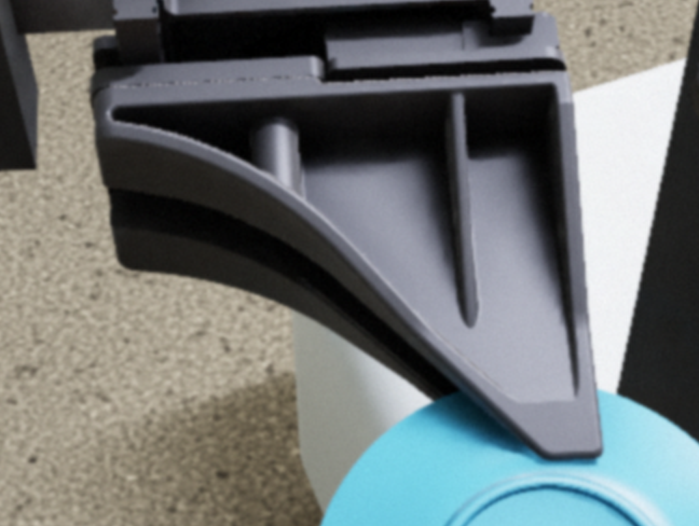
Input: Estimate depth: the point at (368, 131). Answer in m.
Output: That's 0.373 m.
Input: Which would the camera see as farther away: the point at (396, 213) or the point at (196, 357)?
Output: the point at (196, 357)
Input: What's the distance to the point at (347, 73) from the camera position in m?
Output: That's 0.363 m.
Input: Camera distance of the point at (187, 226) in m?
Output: That's 0.388 m.
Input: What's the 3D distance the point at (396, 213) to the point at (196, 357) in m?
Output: Roughly 1.185 m.
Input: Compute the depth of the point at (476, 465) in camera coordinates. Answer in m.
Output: 0.348 m.
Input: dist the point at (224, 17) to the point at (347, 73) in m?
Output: Just about 0.029 m.
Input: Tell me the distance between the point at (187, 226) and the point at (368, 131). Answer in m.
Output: I'd say 0.048 m.
